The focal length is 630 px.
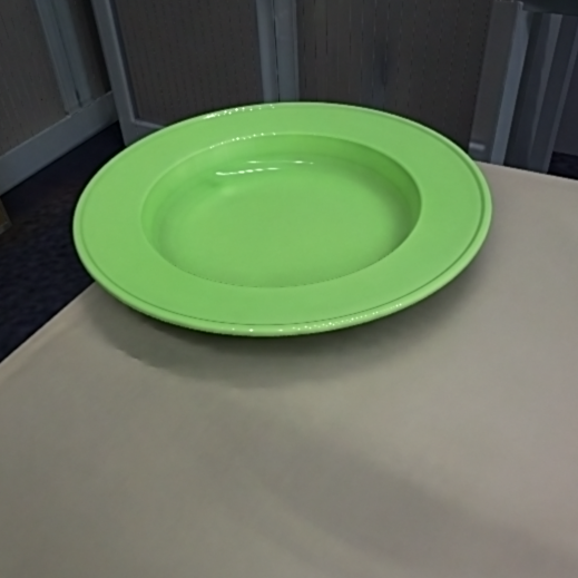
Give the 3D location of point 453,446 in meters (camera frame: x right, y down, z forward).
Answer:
(0.037, 0.035, 0.143)

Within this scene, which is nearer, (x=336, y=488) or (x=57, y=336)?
(x=336, y=488)

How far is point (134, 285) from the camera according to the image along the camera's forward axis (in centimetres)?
16.6

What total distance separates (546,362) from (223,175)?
0.420 ft

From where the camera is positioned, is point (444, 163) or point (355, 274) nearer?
point (355, 274)

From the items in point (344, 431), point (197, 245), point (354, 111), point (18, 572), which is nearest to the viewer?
point (18, 572)

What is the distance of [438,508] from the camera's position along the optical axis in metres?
0.132

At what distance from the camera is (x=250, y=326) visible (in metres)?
0.150

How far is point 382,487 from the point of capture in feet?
0.446

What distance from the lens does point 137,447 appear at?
5.76 inches

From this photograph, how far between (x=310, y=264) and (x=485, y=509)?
8.7cm

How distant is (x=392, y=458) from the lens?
141mm

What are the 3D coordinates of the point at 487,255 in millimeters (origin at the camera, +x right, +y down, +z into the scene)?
(60, -10, 195)

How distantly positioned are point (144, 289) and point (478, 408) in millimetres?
89

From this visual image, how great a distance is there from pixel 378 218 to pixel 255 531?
113 mm

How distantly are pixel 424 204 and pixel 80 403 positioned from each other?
0.113m

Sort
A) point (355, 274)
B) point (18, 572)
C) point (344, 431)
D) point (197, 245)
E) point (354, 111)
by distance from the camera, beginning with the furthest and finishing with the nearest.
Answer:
1. point (354, 111)
2. point (197, 245)
3. point (355, 274)
4. point (344, 431)
5. point (18, 572)

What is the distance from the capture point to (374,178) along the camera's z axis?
222mm

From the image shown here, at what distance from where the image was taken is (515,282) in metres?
0.185

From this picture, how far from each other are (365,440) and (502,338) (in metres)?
0.050

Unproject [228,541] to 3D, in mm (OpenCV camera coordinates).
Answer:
(-12, 52, 128)

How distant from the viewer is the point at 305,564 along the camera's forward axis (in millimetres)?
124

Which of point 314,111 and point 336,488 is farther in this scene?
point 314,111
